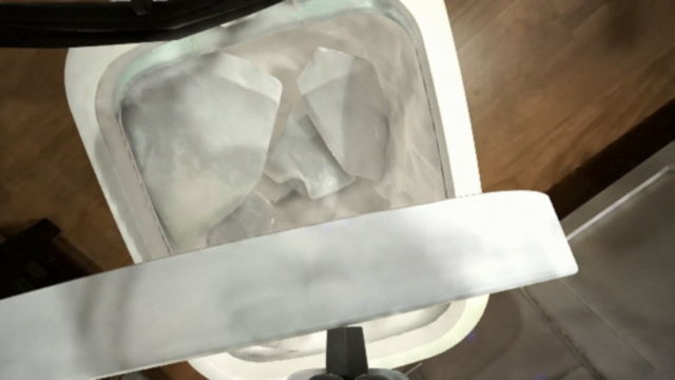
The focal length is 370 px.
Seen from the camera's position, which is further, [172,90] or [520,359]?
[520,359]

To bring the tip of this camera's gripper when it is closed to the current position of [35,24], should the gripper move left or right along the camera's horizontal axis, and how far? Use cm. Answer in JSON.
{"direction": "left", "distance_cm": 6.0}

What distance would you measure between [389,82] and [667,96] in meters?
0.824

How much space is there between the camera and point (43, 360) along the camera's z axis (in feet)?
0.347

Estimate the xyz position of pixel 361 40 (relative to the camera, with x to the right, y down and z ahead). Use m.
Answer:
(0.029, -0.180, 0.448)

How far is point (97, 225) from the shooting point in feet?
3.097

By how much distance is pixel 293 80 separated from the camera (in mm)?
531

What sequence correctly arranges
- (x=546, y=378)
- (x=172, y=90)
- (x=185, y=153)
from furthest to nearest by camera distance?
(x=546, y=378) > (x=185, y=153) > (x=172, y=90)

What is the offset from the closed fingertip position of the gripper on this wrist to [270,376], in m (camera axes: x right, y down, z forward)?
(-0.070, 0.123, 0.227)

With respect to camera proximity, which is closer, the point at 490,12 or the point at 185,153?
the point at 185,153

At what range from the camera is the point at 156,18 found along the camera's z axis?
76 mm

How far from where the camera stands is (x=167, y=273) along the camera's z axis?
10.7cm

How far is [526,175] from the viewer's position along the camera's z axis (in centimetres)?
90.9

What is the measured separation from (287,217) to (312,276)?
46.3 centimetres

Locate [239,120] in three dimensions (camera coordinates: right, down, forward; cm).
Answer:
(-10.4, -7.4, 39.6)

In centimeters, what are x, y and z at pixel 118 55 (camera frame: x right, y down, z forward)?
(-16.5, -10.1, 27.9)

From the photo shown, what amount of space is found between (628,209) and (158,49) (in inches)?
32.52

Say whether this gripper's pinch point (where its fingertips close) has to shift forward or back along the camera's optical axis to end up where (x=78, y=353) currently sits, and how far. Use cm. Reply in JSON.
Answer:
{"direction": "back", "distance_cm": 3.8}

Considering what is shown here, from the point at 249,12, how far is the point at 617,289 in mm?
733

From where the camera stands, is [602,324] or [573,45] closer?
[602,324]

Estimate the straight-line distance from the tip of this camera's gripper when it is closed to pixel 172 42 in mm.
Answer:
276

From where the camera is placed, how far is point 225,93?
36.6 centimetres

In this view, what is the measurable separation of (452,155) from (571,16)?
742mm

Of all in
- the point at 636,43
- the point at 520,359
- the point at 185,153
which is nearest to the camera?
the point at 185,153

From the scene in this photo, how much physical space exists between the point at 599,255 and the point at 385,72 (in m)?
0.551

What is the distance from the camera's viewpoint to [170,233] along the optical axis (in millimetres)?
368

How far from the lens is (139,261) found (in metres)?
0.331
